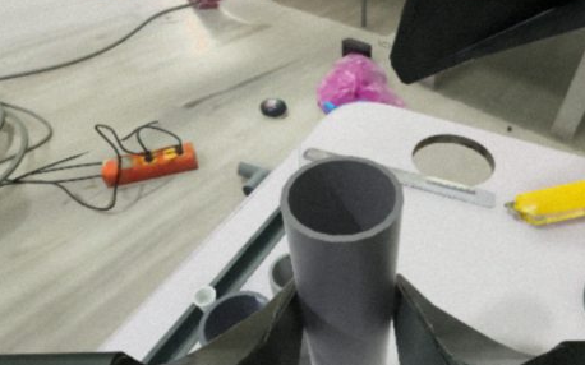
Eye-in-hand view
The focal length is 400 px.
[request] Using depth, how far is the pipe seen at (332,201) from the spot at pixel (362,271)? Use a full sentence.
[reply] The distance of the pipe seen at (332,201) from the spot at pixel (362,271) is about 3.1 cm.
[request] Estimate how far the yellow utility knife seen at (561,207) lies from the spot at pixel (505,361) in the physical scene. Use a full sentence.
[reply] From the spot at pixel (505,361) to the yellow utility knife seen at (561,207) it is 31.1 cm.
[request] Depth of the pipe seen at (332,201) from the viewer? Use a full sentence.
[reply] Seen from the camera, the pipe seen at (332,201) lies at a depth of 12.7 cm.
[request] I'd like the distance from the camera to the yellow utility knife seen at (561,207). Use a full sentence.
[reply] The yellow utility knife seen at (561,207) has a depth from the camera of 30.5 cm.
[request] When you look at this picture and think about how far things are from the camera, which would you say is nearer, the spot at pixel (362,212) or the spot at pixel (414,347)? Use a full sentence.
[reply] Looking at the spot at pixel (362,212) and the spot at pixel (414,347), what sits nearer the lens is the spot at pixel (414,347).
